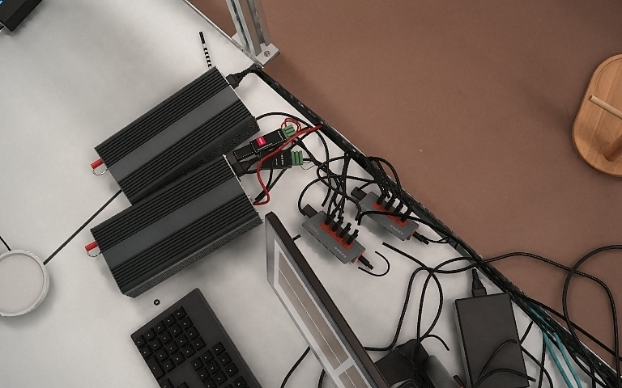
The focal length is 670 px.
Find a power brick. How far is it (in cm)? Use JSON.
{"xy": [480, 322], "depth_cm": 99.7}
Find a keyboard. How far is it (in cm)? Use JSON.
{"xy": [195, 349], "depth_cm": 103.4}
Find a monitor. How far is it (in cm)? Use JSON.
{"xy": [308, 301], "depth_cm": 70.5}
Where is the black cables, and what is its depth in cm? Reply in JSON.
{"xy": [544, 332], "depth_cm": 101.5}
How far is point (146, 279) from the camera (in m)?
1.030
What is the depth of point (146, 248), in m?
1.040
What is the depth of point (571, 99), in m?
1.110
